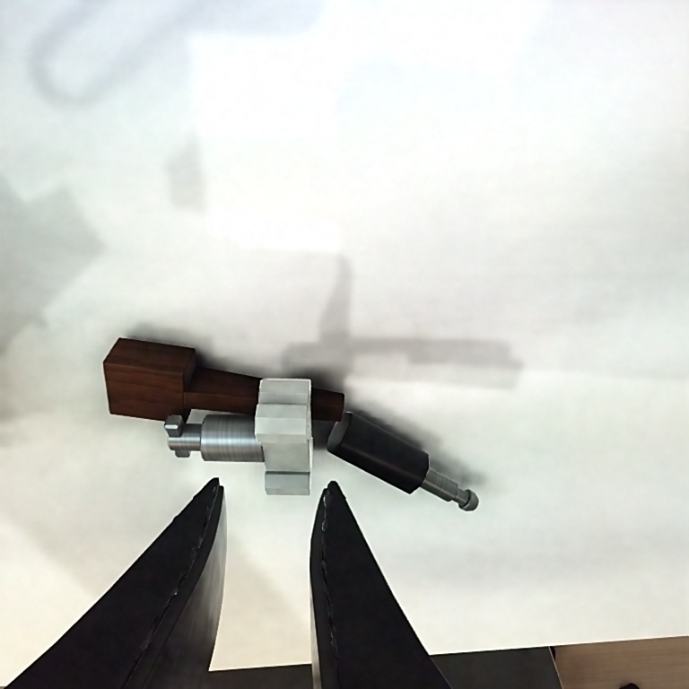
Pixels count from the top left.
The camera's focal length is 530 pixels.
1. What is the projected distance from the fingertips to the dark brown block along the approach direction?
About 1.1 inches.
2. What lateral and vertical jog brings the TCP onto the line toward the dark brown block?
1.1 inches to the left, 0.3 inches up.
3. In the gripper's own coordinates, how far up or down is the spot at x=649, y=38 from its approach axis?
3.3 inches up.
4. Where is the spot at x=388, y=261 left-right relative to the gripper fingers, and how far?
0.9 inches to the right.
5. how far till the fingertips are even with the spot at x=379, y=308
About 1.3 inches.
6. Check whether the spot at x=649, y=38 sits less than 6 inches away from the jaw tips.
Yes.
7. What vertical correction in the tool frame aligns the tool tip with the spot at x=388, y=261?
1.6 inches up.
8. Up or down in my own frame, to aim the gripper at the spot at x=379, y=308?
Up.
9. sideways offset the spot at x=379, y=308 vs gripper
0.9 inches to the right.
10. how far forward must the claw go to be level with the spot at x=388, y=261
About 1.3 inches.
